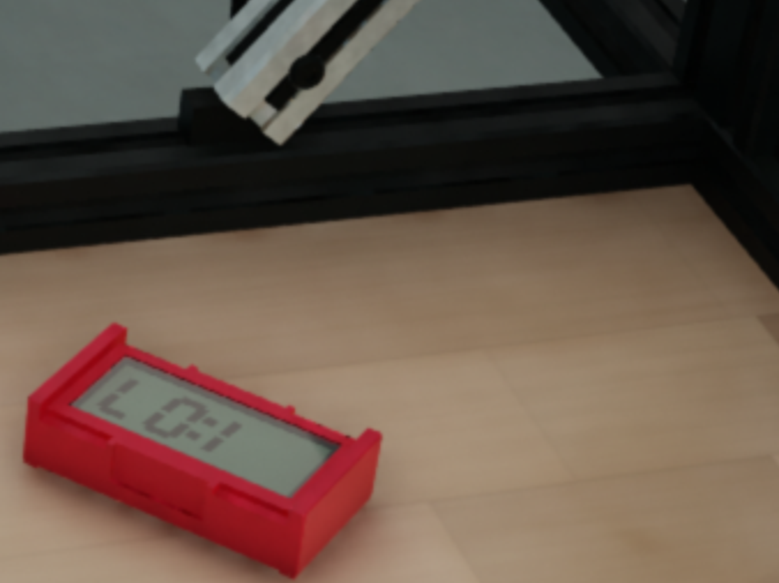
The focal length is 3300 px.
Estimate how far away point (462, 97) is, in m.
0.75
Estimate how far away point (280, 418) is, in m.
0.65
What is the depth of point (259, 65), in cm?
70.6
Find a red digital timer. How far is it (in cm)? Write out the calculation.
Location: (286, 494)
Edges: (46, 380), (354, 513)
Span in pixels = √((354 − 46)² + (513 − 380)²) = 335 px
Real span ≈ 6.6 cm
Depth = focal length × real span ÷ span in pixels = 3300 × 6.6 ÷ 335 = 65.0 cm
